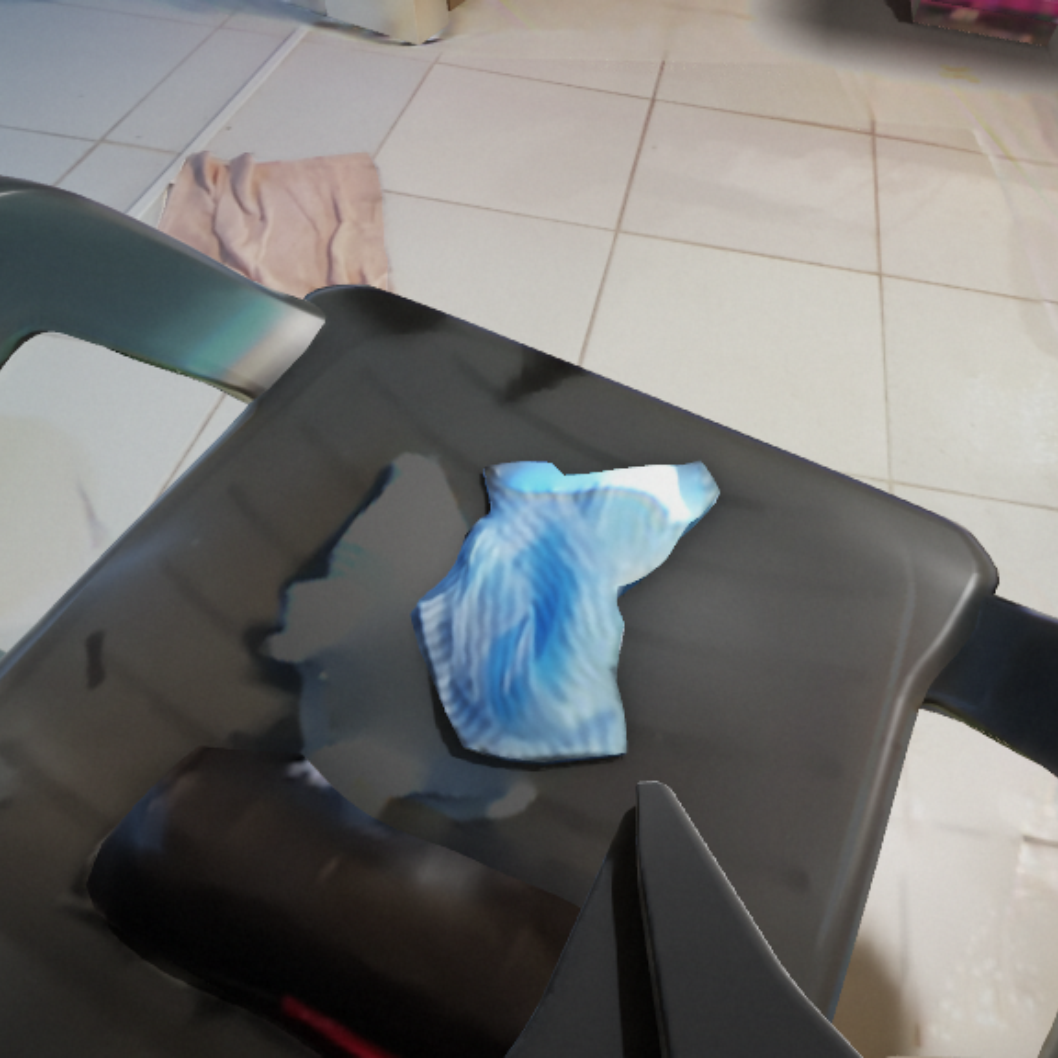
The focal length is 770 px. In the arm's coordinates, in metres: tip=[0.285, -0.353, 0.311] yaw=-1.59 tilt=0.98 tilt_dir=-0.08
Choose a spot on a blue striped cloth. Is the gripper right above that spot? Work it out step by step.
Blue striped cloth: pixel (520, 575)
Where the gripper would land: (572, 990)
Error right in the picture ≈ -0.031 m
Error up in the picture ≈ 0.161 m
Picture right, in the arm's axes = (cos(yaw), sin(yaw)) = (cos(-1.59), sin(-1.59)) = (-0.019, -1.000)
Picture up, in the arm's axes = (-sin(yaw), cos(yaw)) = (1.000, -0.019)
Move = error right * picture right + error up * picture up = -0.031 * (-0.019, -1.000) + 0.161 * (1.000, -0.019) = (0.162, 0.028) m
Goal = tip + move = (0.285, -0.353) + (0.162, 0.028) = (0.447, -0.325) m
Length of the move = sqrt(0.162^2 + 0.028^2) = 0.164 m
Lined up (within 0.02 m)? 0.164 >= 0.02, so no
